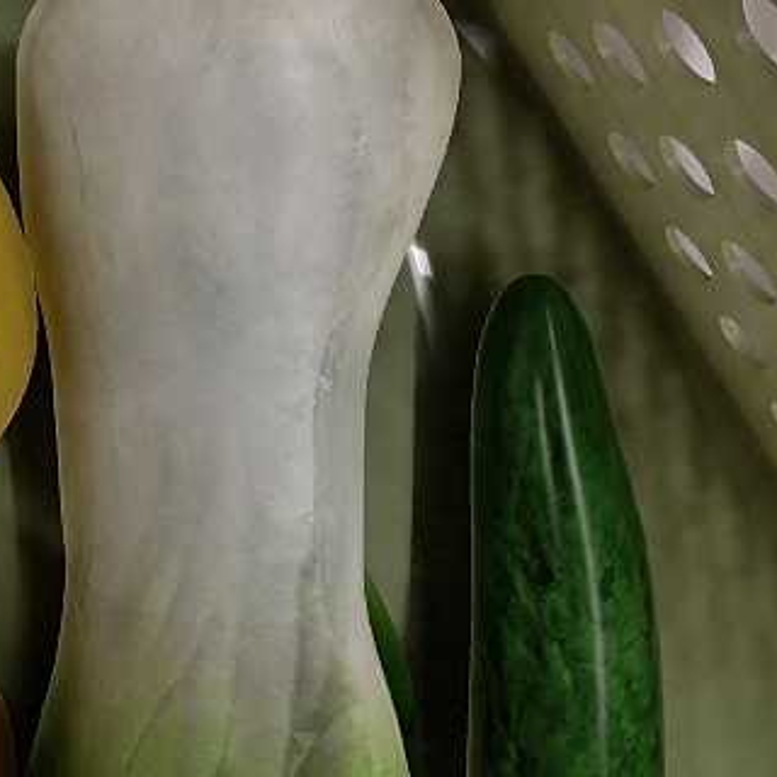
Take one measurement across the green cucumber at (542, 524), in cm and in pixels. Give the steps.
Real size ≈ 2.2 cm
Edges: (471, 524), (642, 524)
Apparent size = 642 - 471 = 171 px
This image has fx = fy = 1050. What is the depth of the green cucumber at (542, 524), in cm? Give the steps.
Depth = focal length · real size / apparent size = 1050 · 2.2 / 171 = 13.5 cm
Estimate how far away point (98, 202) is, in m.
0.112
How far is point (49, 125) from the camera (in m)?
0.113
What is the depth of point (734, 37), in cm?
8.9
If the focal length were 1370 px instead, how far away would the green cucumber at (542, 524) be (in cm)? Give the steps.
Depth = focal length · real size / apparent size = 1370 · 2.2 / 171 = 17.6 cm
